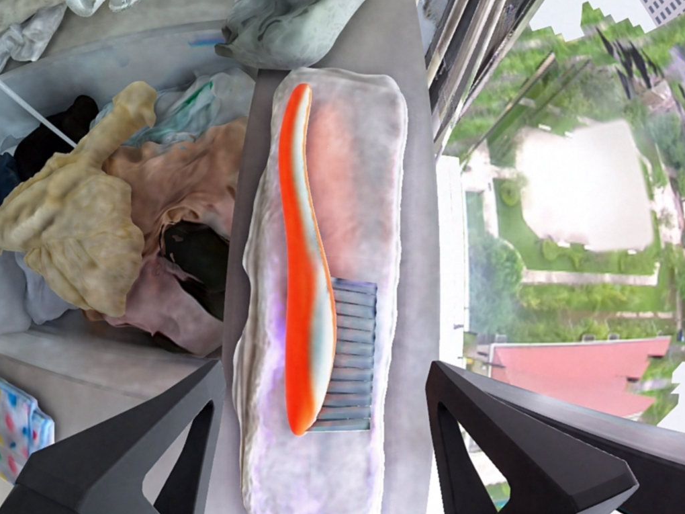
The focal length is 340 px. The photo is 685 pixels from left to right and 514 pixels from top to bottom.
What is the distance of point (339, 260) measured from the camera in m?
0.192

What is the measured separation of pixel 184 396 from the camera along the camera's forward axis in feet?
0.258

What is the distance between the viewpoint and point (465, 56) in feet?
1.311

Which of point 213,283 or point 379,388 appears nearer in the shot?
point 379,388

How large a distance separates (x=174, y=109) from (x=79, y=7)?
16.6cm

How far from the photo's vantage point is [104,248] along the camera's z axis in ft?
0.766

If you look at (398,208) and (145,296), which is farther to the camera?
(145,296)

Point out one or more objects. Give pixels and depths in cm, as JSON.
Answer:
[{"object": "orange brush", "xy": [325, 398], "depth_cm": 14.6}, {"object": "black garment", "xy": [201, 247], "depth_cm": 29.0}, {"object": "pale yellow garment", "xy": [50, 220], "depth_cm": 24.0}]

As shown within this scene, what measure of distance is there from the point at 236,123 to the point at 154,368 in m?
0.253

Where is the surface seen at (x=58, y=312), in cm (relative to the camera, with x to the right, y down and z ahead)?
(-35.3, 6.9, 31.2)

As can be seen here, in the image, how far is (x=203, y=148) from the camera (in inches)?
12.25

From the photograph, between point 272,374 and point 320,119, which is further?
point 320,119

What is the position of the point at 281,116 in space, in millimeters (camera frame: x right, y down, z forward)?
(-41, -93, 209)

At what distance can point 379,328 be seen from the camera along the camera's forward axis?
192 millimetres

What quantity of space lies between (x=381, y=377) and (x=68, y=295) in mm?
271

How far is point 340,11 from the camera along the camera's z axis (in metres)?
0.217

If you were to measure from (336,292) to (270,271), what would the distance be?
48 millimetres

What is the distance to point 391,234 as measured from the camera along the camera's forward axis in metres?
0.199
